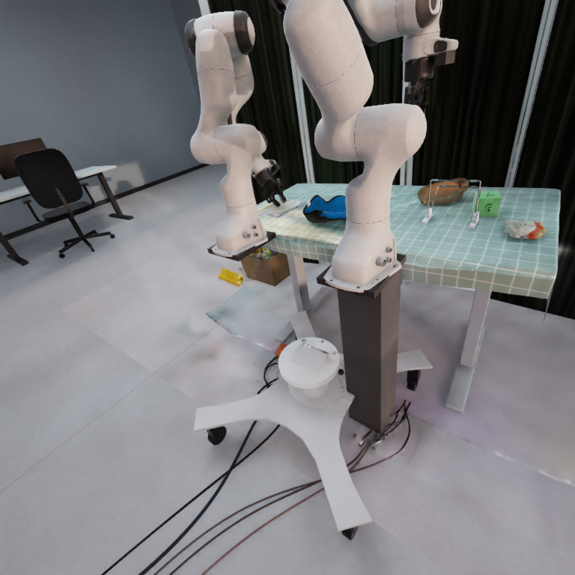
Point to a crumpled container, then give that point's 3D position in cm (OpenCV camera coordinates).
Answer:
(517, 230), at (65.1, -16.2, 84.3)

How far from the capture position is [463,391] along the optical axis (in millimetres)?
1243

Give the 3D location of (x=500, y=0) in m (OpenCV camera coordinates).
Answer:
(0.791, -1.066, 1.106)

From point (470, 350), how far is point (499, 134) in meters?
0.959

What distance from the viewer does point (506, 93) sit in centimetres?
123.4

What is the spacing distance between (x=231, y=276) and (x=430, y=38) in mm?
1914

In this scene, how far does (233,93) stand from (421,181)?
110.4cm

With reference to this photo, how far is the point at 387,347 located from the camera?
970 millimetres

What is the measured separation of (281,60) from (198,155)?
112.6 cm

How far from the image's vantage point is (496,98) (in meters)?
1.258

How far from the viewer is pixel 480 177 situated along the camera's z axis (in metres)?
1.435

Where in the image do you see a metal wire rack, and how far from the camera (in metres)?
[473, 224], 0.938 metres

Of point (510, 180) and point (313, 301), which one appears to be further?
point (313, 301)

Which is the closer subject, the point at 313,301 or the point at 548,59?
the point at 548,59

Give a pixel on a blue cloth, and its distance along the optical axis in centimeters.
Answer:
(325, 214), 107.8 centimeters

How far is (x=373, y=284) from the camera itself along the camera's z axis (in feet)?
2.467

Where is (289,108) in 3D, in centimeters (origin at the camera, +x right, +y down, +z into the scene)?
(1.1, -108.8, 180.9)

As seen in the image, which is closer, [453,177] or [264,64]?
[453,177]

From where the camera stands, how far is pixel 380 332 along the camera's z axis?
2.900 ft

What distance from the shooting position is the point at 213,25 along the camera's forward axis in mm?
887
